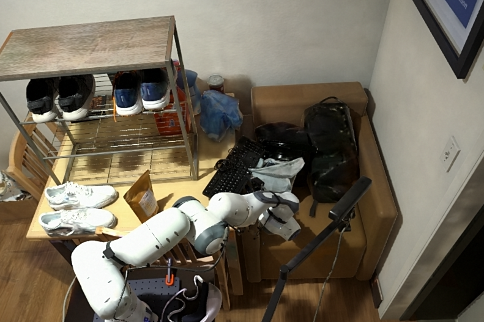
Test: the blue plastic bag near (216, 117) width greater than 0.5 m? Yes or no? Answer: no
